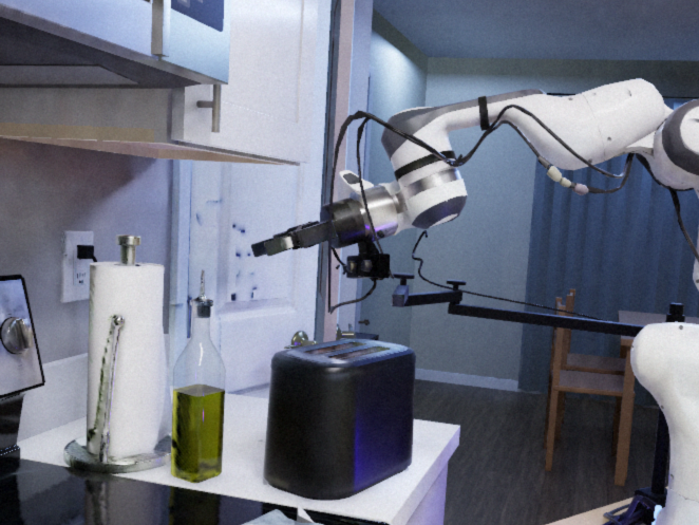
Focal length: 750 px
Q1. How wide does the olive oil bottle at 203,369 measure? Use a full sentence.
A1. The breadth of the olive oil bottle at 203,369 is about 7.3cm.

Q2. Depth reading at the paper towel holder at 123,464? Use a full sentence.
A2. In camera coordinates, the paper towel holder at 123,464 has a depth of 109.4cm.

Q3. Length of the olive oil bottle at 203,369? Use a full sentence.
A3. In the real world, the longest dimension of the olive oil bottle at 203,369 is about 23.4cm.

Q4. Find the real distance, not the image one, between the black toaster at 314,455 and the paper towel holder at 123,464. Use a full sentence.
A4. The black toaster at 314,455 and the paper towel holder at 123,464 sit about 29.2cm from each other.

